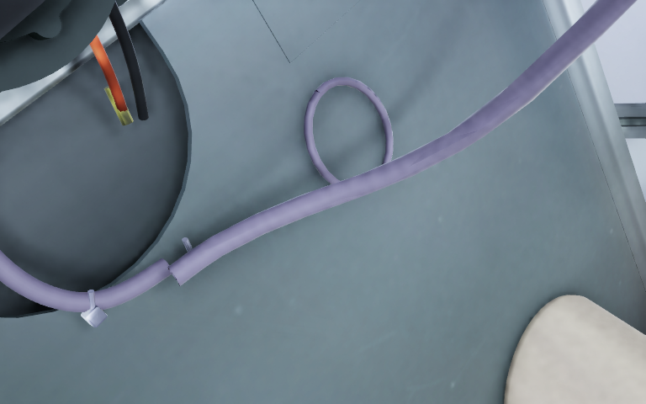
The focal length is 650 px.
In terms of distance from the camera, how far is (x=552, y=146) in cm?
36.2

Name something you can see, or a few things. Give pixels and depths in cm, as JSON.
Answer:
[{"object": "light purple ring", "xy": [326, 84], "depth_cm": 25.4}]

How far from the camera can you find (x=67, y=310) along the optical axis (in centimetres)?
19.7

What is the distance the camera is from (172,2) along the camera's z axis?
0.705 ft

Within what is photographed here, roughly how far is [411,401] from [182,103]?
177mm

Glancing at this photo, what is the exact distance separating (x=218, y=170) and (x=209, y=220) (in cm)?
1.8

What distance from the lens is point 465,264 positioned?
0.324 metres

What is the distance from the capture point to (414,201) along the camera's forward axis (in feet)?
0.973

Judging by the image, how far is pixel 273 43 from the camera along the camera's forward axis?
9.49 inches

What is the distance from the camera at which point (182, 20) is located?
0.218m

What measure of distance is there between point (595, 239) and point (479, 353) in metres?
0.120

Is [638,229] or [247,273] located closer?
[247,273]

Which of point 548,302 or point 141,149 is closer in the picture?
point 141,149

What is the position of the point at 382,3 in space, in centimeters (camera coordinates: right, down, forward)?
(2.5, -8.3, 27.3)

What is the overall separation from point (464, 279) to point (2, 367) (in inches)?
8.36

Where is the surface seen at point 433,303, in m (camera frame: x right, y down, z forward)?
(0.053, 0.049, 0.312)

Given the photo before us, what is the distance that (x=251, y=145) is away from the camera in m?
0.239

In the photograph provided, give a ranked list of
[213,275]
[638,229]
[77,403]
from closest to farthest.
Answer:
[77,403]
[213,275]
[638,229]
